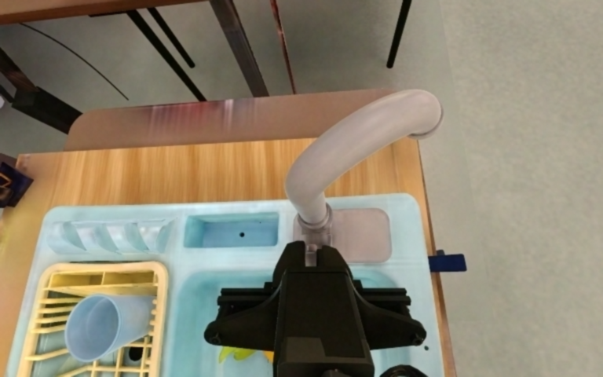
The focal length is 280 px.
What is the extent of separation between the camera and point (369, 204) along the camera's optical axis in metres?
0.262

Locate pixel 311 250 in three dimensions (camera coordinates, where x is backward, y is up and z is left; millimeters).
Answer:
(-178, -40, -6)

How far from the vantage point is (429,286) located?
0.238m

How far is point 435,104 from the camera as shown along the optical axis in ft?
0.397

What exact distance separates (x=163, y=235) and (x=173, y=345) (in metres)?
0.100

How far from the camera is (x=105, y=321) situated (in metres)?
0.256

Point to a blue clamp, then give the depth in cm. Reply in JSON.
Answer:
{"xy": [442, 261], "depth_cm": 27.9}

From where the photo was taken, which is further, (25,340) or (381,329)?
(25,340)

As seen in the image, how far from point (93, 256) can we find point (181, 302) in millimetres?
104

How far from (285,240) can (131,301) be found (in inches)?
5.66

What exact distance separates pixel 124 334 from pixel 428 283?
255mm

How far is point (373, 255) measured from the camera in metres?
0.237

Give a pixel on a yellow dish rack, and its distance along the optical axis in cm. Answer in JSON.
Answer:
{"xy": [66, 276], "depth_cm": 28.6}

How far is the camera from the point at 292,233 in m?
0.263

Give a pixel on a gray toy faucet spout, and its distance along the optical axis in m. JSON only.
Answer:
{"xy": [399, 107], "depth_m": 0.110}

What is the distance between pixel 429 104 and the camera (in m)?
0.118

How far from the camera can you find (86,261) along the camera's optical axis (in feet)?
0.923

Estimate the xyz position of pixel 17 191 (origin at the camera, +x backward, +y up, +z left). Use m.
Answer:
(-0.400, -0.004, 0.408)

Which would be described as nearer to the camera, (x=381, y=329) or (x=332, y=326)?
(x=332, y=326)

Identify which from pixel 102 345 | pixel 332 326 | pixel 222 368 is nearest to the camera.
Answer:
pixel 332 326

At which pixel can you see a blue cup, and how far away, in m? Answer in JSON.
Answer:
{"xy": [100, 331], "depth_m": 0.249}
